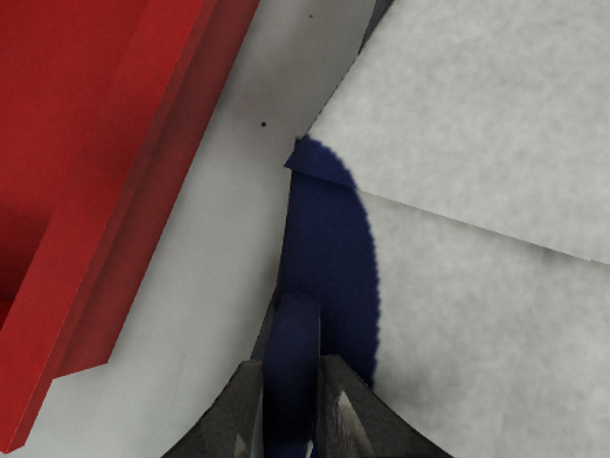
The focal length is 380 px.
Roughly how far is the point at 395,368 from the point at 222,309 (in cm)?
11.3

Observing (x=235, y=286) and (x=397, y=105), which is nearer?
(x=397, y=105)

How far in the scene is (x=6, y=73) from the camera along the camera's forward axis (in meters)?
0.223

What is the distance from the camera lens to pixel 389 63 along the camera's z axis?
0.106m

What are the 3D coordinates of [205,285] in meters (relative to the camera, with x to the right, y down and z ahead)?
(-0.052, 0.029, 0.194)

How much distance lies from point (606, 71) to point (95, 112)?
0.226m

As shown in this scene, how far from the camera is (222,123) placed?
0.209 m

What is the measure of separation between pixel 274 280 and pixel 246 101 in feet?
0.326

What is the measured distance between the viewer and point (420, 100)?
0.103 metres

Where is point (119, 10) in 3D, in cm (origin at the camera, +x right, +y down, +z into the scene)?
(-11.1, -13.1, 22.2)

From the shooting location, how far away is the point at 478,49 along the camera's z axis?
10.3cm

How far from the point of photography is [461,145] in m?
0.100

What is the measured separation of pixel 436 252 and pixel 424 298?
12 mm

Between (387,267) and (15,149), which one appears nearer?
(387,267)

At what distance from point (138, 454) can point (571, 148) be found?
0.214 m

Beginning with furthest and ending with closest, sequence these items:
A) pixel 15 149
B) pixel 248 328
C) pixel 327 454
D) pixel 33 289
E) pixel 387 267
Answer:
pixel 15 149 → pixel 248 328 → pixel 33 289 → pixel 387 267 → pixel 327 454

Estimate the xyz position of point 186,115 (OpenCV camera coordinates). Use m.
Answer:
(-0.059, -0.056, 0.184)

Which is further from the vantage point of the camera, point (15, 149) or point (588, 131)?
point (15, 149)

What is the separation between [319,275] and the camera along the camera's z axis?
0.104m

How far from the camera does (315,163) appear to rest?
0.106 m

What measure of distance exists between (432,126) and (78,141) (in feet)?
0.647

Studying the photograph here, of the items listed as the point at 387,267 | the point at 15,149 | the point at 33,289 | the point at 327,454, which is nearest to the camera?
the point at 327,454

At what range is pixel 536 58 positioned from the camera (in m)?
0.101
